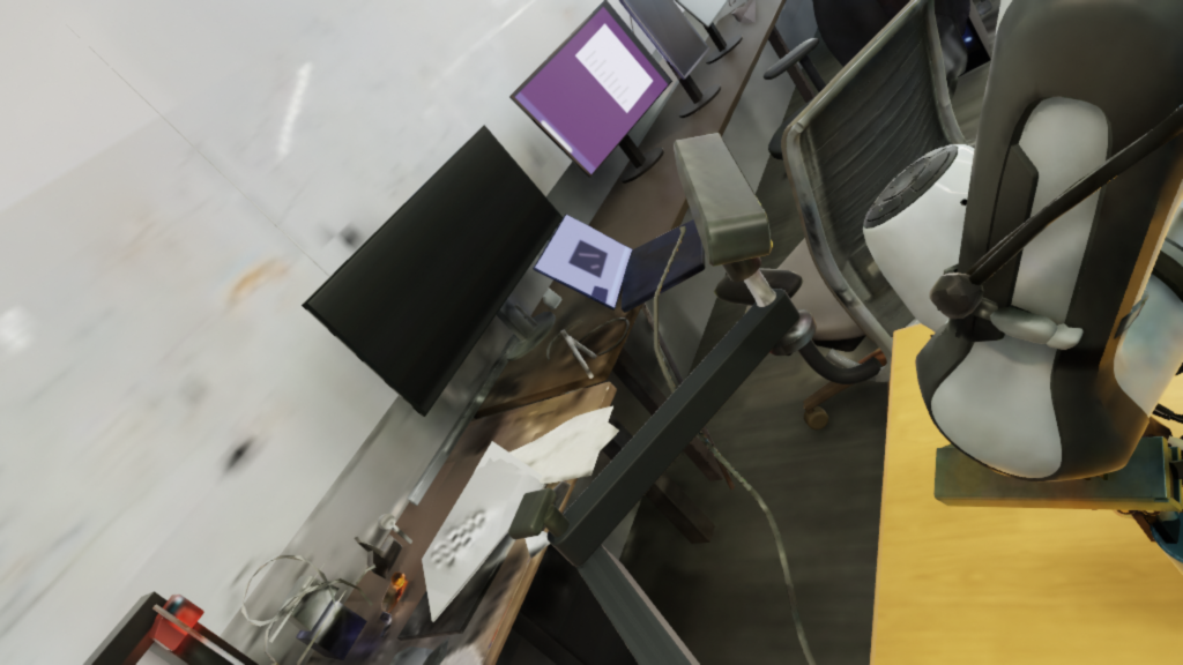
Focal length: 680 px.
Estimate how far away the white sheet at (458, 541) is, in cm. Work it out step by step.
Actual size ≈ 27.7 cm
Opposite edges: (425, 582), (519, 467)
Size in pixels = sqrt((519 - 425)^2 + (582 - 467)^2) = 149 px
Depth = focal length * actual size / size in pixels = 680 * 27.7 / 149 = 126.4 cm
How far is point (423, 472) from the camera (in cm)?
174.3
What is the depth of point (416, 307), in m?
1.706
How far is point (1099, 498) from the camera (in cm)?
39.0
